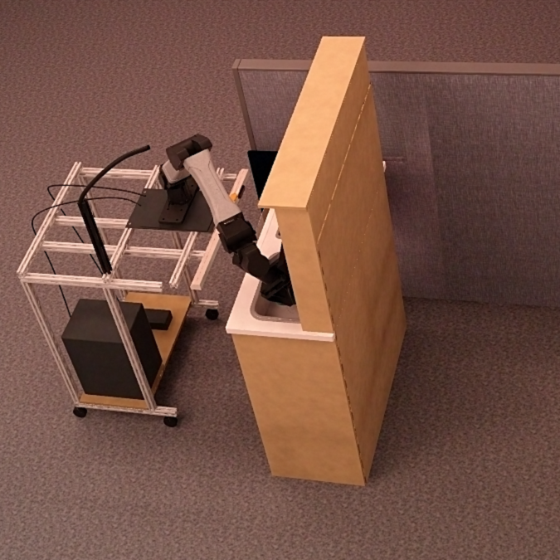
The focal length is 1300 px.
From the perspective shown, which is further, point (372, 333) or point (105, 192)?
point (105, 192)

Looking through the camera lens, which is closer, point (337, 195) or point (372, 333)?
point (337, 195)

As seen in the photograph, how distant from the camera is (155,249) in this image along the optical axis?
3560mm

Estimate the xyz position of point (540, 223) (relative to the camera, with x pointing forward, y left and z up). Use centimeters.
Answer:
(376.1, -75.2, 16.3)

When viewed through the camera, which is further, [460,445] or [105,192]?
[105,192]

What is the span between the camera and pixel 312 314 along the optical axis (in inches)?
124.97

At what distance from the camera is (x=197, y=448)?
3.847m

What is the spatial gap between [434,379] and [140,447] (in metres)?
0.901

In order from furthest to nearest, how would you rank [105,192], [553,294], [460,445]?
[105,192], [553,294], [460,445]

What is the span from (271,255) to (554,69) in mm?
879

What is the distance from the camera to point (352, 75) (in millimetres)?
3215

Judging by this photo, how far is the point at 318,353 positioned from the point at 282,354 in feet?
0.332

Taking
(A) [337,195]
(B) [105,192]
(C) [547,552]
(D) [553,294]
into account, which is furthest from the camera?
(B) [105,192]

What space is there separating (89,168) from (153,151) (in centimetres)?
104.0

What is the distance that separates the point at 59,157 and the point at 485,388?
78.71 inches

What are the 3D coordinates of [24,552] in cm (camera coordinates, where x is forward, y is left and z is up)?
(368.6, 72.6, -77.5)

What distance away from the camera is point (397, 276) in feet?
12.708

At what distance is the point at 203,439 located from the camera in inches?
152.28

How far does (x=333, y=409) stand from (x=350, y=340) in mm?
200

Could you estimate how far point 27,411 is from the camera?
4067 mm

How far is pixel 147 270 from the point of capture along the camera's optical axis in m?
4.428

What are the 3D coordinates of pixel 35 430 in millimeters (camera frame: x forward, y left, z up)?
(4003, 754, -465)

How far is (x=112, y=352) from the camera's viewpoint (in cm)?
375.9
